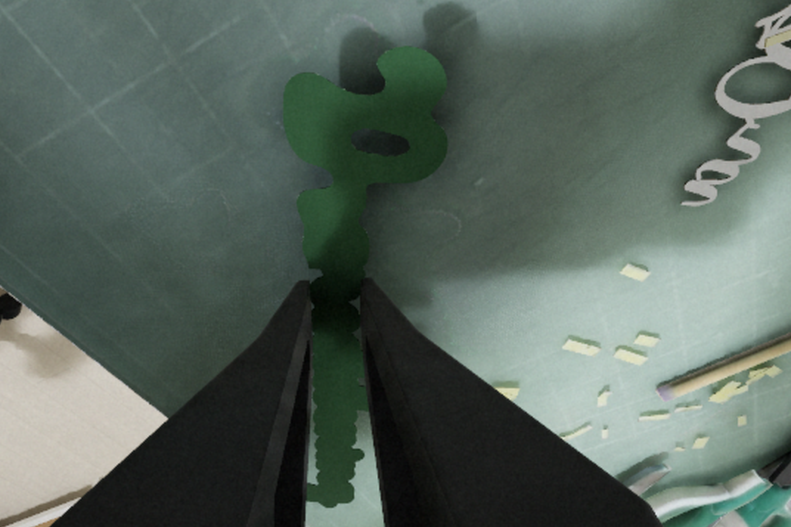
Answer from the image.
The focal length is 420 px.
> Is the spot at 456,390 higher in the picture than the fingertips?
No
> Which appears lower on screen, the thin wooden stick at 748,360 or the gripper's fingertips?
The thin wooden stick at 748,360
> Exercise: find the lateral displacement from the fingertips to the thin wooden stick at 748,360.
Right 16.0 centimetres
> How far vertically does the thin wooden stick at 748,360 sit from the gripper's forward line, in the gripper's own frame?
Down 5.5 centimetres
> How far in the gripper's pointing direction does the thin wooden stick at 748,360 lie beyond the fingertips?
About 2.0 centimetres
